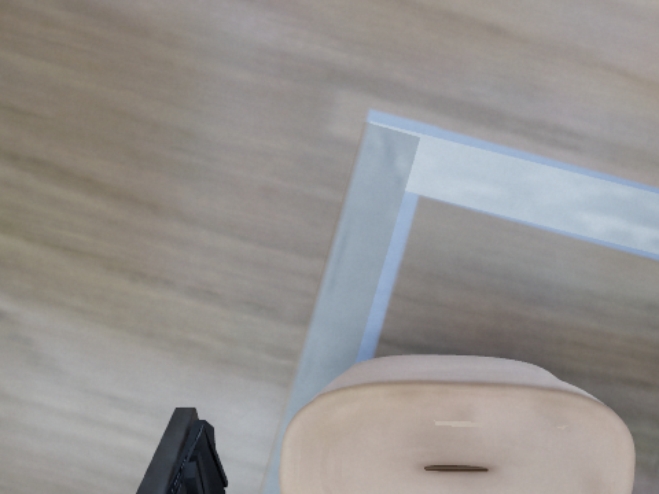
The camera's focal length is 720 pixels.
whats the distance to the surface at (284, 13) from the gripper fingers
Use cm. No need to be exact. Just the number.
13
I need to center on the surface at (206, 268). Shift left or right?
left
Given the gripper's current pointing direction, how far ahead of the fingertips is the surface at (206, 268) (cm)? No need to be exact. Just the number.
7
